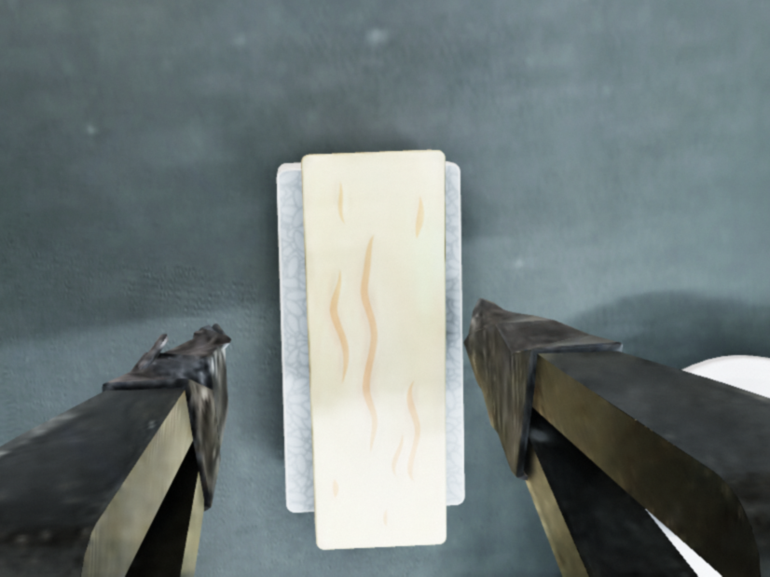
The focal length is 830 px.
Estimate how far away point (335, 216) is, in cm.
14.7
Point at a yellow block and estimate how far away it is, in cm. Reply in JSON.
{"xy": [346, 215], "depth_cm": 14.7}
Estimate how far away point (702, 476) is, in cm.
7.9
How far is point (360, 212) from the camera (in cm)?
14.7
